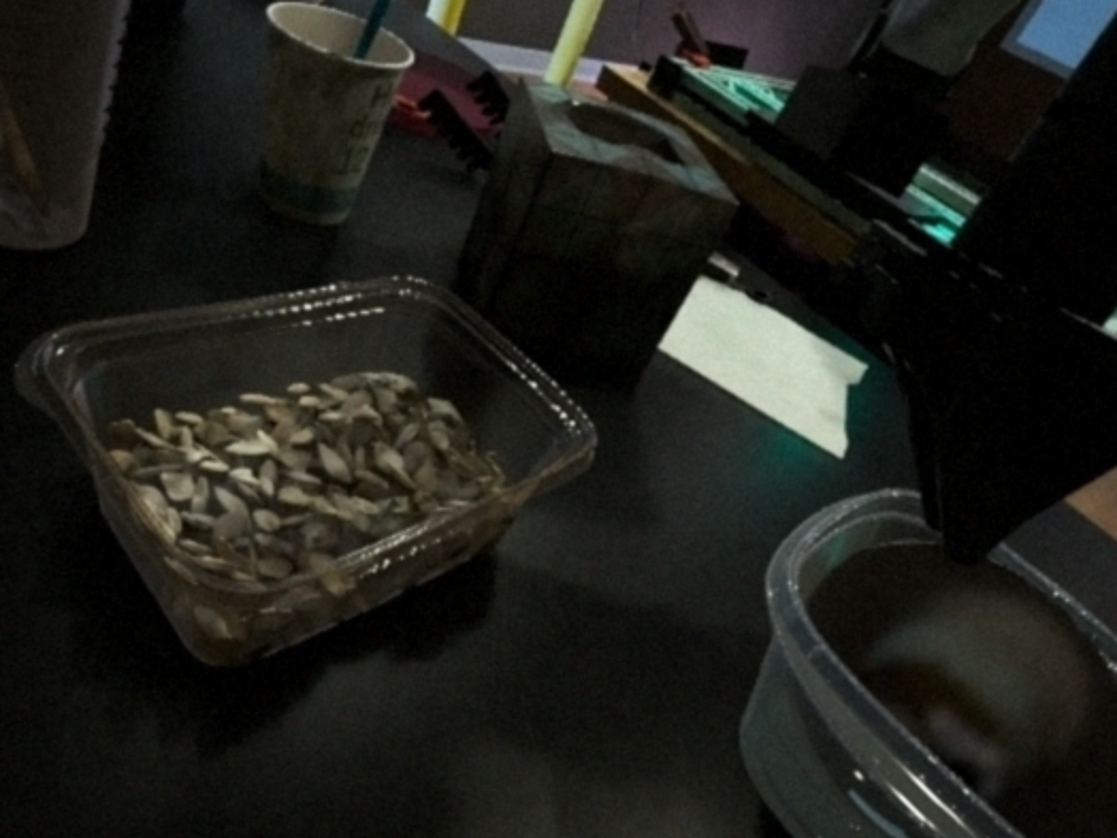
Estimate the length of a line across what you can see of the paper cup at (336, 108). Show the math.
Real span ≈ 13.3 cm
Edges: (330, 223), (341, 13)
Span in the image = √((341 - 330)² + (223 - 13)²) = 210 px
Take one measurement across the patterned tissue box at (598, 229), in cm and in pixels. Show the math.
Real span ≈ 16.5 cm
Edges: (551, 370), (638, 113)
Span in the image = √((638 - 551)² + (370 - 113)²) = 271 px
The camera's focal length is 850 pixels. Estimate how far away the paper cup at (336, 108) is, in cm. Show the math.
Distance = focal length · real span / span in the image = 850 · 13.3 / 210 = 53.8 cm
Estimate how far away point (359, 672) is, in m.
0.308
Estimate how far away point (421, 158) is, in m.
0.701
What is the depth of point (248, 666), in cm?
29.1
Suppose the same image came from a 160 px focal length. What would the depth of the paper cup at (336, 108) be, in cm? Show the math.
Distance = focal length · real span / span in the image = 160 · 13.3 / 210 = 10.1 cm
